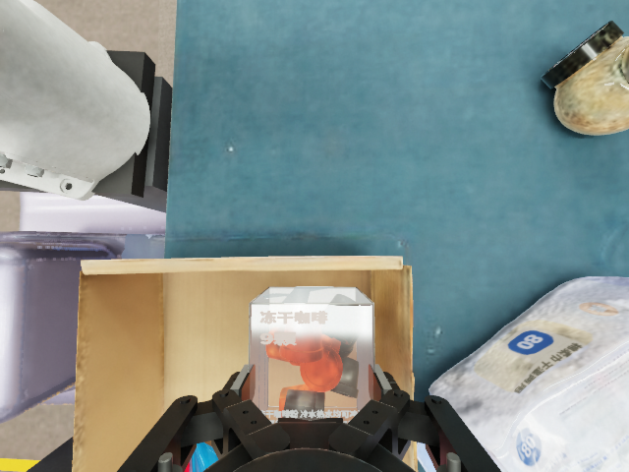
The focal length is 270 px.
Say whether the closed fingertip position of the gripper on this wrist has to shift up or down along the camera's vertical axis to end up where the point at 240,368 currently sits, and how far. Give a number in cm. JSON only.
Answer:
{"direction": "down", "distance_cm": 5.2}

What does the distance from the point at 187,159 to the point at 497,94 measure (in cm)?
38.8

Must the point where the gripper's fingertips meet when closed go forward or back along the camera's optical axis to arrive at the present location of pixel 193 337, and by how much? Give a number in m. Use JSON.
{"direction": "forward", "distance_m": 0.118}

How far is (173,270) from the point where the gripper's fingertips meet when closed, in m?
0.130

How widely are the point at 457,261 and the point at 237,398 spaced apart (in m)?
0.278

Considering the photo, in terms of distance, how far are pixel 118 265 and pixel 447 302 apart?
1.081ft

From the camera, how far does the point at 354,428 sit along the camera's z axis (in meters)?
0.107

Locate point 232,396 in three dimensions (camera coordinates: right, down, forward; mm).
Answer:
(-44, 86, 144)

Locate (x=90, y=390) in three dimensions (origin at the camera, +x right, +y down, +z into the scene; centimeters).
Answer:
(-18.0, 12.5, 21.5)

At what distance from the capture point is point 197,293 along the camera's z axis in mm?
314

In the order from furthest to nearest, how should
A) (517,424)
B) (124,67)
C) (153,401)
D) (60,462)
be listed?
(60,462) → (124,67) → (153,401) → (517,424)

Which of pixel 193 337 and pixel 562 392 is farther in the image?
pixel 193 337

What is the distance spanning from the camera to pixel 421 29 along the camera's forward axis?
334mm

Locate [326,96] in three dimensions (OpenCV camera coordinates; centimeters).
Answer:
(1.5, -17.2, 33.0)

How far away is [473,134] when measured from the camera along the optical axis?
32.5 cm

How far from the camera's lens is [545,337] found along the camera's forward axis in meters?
0.252

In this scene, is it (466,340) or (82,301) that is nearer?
(82,301)

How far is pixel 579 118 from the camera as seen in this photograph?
0.951 feet

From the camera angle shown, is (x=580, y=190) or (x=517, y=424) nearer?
(x=517, y=424)

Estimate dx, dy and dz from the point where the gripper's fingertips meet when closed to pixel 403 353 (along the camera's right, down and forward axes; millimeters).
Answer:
(73, -6, 22)

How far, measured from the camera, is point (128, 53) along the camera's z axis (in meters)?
0.317

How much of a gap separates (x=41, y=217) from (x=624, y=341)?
1.067 meters

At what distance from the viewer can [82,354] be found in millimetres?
208

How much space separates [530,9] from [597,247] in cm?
30.3

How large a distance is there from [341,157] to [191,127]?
189 mm

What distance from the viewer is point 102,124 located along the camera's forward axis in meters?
0.268

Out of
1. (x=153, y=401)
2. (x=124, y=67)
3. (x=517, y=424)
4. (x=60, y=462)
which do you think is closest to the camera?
(x=517, y=424)
